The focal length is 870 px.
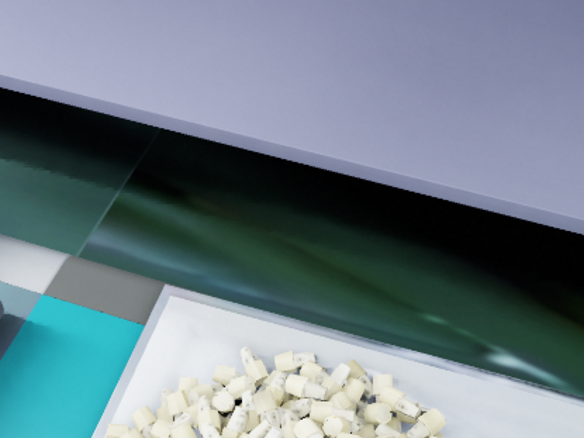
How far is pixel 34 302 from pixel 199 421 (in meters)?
0.273

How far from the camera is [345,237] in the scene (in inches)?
40.00

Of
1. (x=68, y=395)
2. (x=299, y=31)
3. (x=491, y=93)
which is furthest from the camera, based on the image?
(x=68, y=395)

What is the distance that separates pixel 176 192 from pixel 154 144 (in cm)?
8.6

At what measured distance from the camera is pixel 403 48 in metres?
0.675

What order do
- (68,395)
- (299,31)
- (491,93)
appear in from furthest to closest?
(68,395), (299,31), (491,93)

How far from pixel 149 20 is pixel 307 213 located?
0.385m

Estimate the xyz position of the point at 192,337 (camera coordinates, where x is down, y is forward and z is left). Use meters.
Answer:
(0.123, 0.924, 0.103)

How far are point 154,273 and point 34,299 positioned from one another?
13.0cm

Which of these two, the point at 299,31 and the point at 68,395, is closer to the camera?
the point at 299,31

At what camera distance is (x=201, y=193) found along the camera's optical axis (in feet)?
3.508

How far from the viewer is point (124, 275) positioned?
989mm

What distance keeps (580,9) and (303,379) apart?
0.415 metres

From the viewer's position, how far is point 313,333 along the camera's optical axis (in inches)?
35.57

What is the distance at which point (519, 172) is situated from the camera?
596 mm

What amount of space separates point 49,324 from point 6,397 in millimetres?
87

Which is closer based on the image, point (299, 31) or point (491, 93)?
point (491, 93)

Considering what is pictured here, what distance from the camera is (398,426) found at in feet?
2.728

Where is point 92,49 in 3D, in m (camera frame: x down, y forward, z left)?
(-0.133, 0.697, 0.156)

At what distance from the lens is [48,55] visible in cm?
69.7

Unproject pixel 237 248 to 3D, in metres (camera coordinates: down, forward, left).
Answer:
(0.034, 1.018, 0.062)

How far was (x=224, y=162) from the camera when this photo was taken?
1095 millimetres
